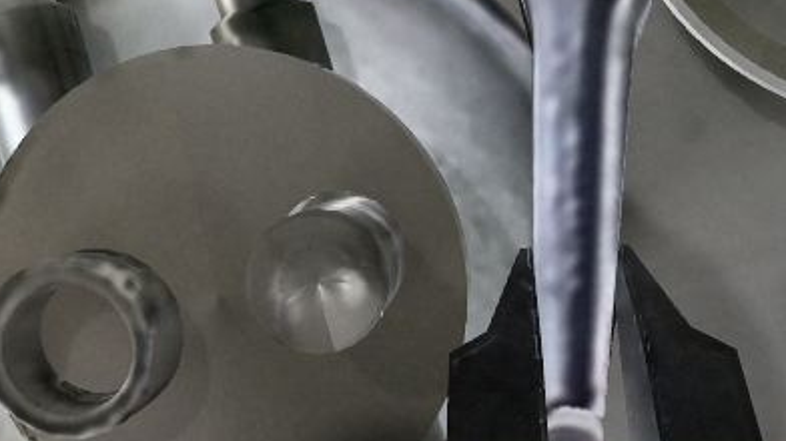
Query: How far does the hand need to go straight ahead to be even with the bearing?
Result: 14 millimeters
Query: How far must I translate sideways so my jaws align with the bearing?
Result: 98 millimeters left
